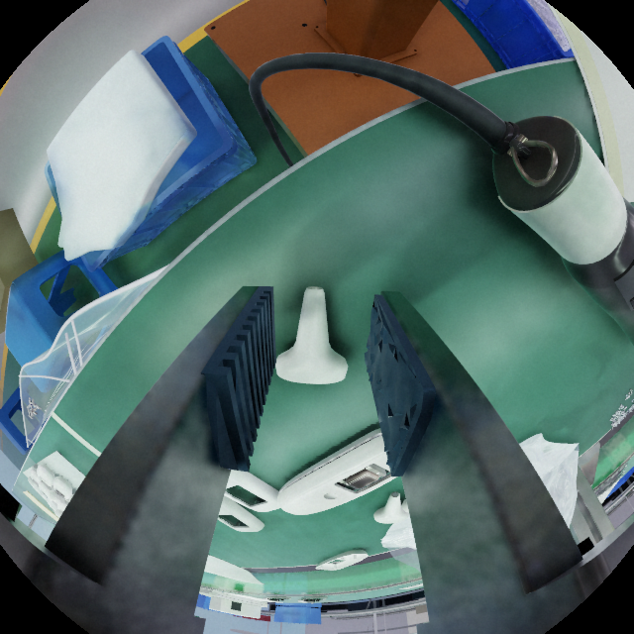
Operator: Checking: how far is the small white tip cap at (314, 369) from my camera right now? [centimetres] Round it.
Robot: 9 cm
Operator: Depth estimate for the black electric screwdriver at (595, 235), please. [centimetres] Round it.
Robot: 4 cm
Operator: Compare the depth of the spot at (379, 110) and the spot at (499, 554). Which is farther?
Robot: the spot at (379, 110)
Operator: how far away is the spot at (197, 377) from the camera in this shot
[centimetres] Round it.
Robot: 3 cm
Operator: What is the depth value of the spot at (374, 217)? [centimetres] Round it.
Robot: 8 cm
Operator: What's the range from the camera to the spot at (437, 170)? [centimetres] Round it.
Robot: 8 cm
Operator: Camera-to-spot at (460, 292) range? [centimetres] Round it.
Robot: 9 cm
Operator: i need the depth for the spot at (36, 199)
[centimetres] Round it.
Robot: 69 cm
